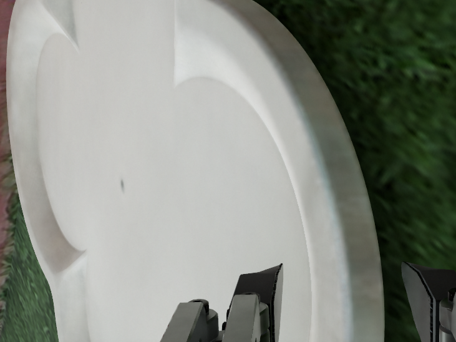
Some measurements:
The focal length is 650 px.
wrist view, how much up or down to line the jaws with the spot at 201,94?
up by 2.3 inches
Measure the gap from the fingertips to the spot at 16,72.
17.2 inches
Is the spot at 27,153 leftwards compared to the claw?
yep
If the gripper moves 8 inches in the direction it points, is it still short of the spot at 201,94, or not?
nope
